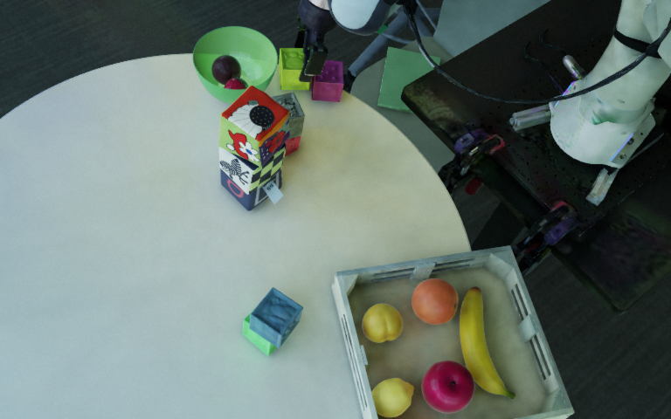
point (666, 195) z-depth (cm) = 142.8
point (381, 398) z-depth (cm) = 105.9
point (28, 371) z-depth (cm) = 106.2
